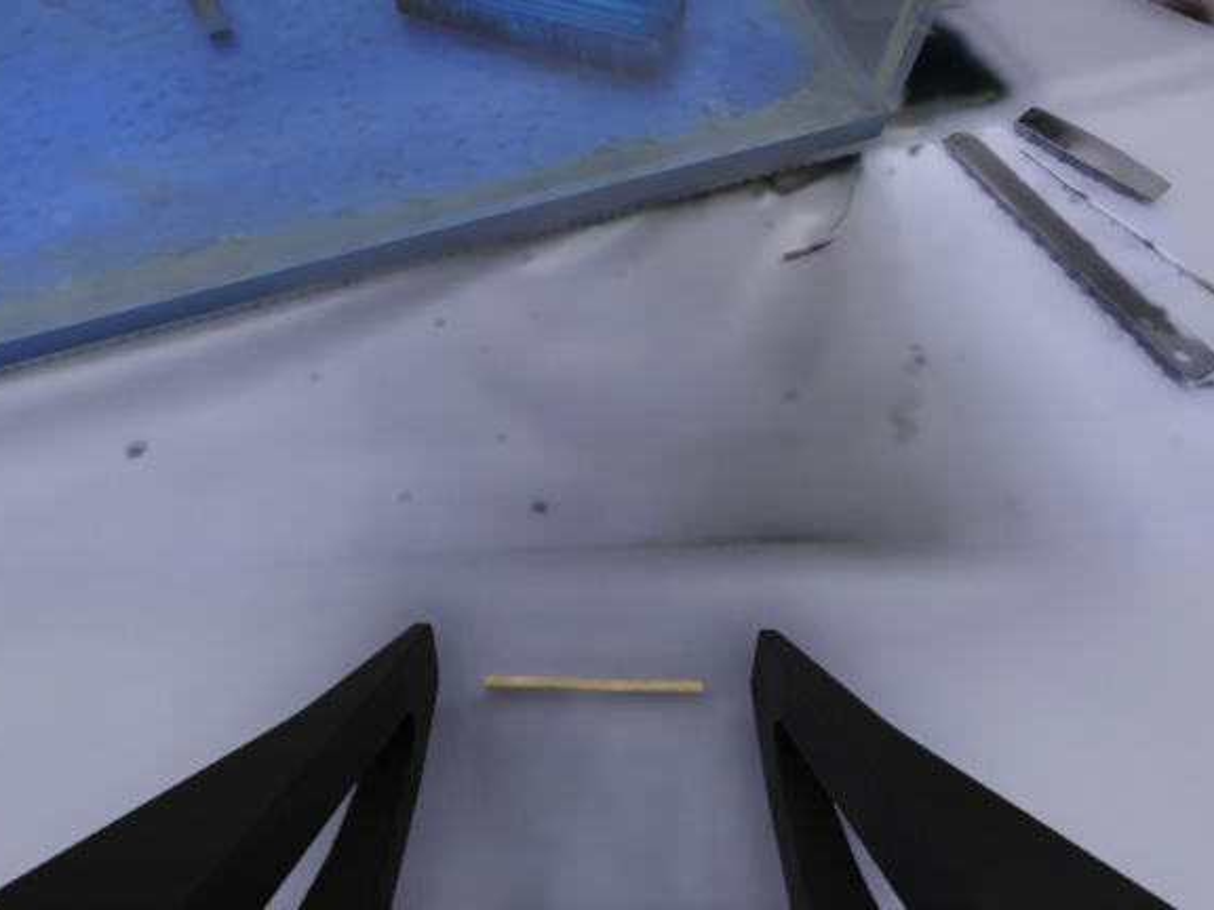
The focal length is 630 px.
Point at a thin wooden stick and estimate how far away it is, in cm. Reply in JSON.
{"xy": [603, 685], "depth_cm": 12.0}
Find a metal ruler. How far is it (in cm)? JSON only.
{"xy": [1025, 205], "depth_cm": 15.8}
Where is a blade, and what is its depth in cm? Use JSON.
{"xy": [1134, 180], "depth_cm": 15.9}
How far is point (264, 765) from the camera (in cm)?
6.7
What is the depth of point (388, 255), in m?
0.159
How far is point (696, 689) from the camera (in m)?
0.119
